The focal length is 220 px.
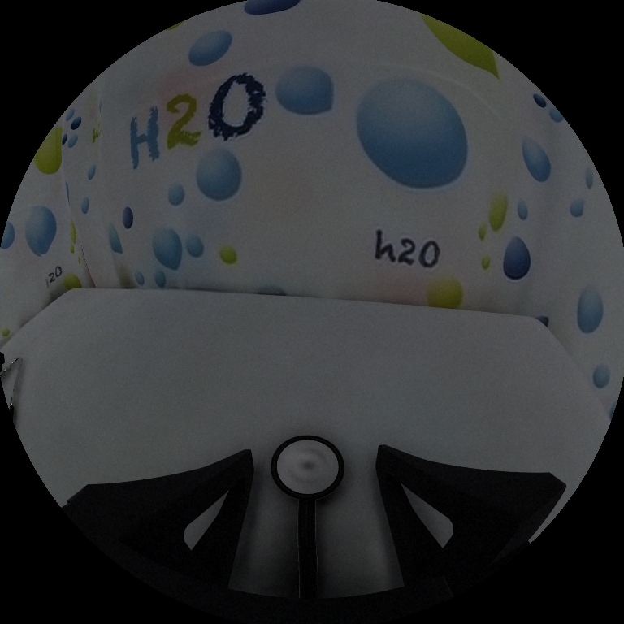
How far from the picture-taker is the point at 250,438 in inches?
4.33

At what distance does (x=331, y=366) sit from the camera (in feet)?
0.53

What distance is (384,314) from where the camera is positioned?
223 millimetres

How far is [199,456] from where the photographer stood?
0.10 metres

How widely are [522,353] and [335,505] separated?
23.6 centimetres

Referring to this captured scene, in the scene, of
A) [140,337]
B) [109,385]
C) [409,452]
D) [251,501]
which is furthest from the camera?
[140,337]

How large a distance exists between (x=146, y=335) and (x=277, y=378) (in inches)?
6.11

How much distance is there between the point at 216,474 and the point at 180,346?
0.514 feet

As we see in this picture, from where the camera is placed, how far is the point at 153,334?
7.41 inches

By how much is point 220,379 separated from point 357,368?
10.2 cm

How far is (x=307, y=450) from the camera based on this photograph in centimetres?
9.1

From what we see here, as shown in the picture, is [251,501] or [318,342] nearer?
[251,501]

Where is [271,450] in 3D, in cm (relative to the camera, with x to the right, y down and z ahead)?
(-2.2, 7.7, 10.4)

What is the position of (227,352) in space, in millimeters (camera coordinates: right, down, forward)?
(-70, 34, 173)

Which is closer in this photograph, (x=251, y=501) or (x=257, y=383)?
(x=251, y=501)

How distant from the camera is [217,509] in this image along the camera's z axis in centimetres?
7.1

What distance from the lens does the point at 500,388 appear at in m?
0.13

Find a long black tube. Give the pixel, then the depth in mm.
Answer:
(309, 524), 62 mm
